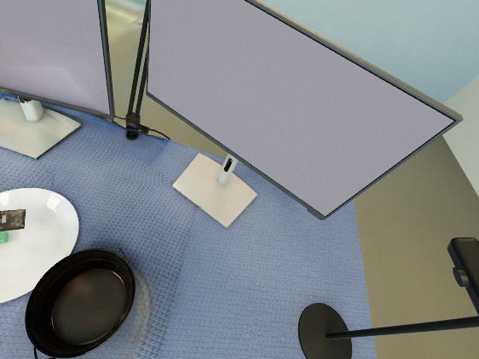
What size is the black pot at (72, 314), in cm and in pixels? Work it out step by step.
Actual size ≈ 17.0 cm
Opposite edges: (64, 257), (95, 349)
Apparent size = sqrt((95 - 64)^2 + (349 - 257)^2) = 97 px
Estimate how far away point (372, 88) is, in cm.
35.0
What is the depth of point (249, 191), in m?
0.786
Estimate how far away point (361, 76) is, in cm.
34.9
